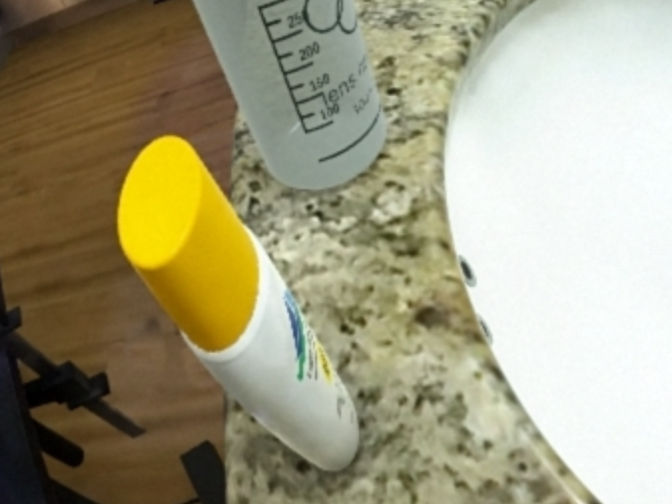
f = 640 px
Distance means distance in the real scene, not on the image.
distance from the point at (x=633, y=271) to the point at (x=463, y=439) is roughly 191 millimeters
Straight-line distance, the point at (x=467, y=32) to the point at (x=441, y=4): 36 millimeters.
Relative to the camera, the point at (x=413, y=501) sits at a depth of 185 millimeters.
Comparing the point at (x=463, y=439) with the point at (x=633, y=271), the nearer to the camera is the point at (x=463, y=439).
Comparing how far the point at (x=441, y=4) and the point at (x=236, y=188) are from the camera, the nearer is the point at (x=236, y=188).
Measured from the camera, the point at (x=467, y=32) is 319 millimeters away.
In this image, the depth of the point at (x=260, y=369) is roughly 137 millimeters.
